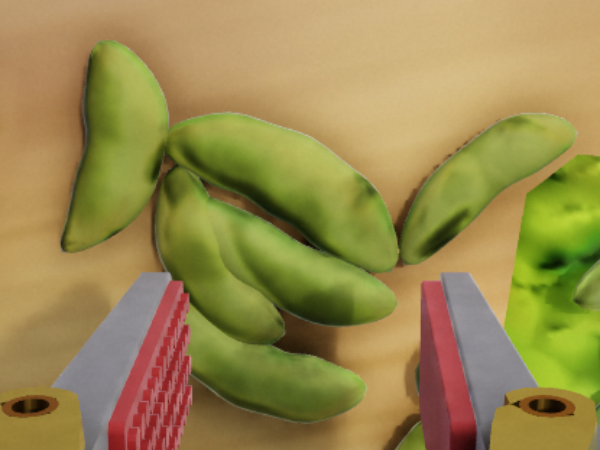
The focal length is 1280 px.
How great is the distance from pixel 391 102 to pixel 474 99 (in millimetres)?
16

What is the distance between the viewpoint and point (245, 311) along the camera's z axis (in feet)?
0.816

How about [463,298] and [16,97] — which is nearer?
[463,298]

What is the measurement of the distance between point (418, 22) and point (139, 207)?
63mm

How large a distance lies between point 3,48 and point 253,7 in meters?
0.047

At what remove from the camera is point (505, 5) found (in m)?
0.238

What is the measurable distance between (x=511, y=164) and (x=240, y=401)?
0.234 feet

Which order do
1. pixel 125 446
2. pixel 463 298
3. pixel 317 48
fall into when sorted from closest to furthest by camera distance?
pixel 125 446 → pixel 463 298 → pixel 317 48

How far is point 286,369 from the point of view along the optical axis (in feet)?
0.834

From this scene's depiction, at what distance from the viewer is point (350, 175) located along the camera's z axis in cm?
24.2

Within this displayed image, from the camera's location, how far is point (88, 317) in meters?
0.258

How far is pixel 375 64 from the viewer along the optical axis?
242mm

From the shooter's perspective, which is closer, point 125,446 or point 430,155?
point 125,446

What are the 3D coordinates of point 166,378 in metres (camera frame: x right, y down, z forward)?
(-0.019, 0.021, 0.180)

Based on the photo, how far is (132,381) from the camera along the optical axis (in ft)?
0.524

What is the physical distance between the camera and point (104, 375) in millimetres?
159

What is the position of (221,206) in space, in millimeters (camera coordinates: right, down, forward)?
(-15, -4, 244)
